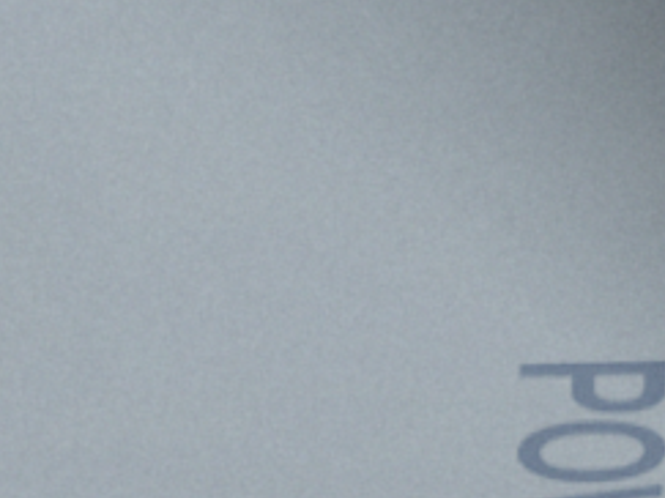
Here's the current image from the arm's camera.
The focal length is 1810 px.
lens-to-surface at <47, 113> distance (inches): 2.1
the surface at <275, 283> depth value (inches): 2.2
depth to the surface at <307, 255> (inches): 2.1
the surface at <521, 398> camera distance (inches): 2.2
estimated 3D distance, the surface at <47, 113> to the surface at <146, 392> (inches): 0.4
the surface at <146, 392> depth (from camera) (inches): 2.2
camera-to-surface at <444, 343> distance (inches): 2.2
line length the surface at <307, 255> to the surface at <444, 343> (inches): 0.2
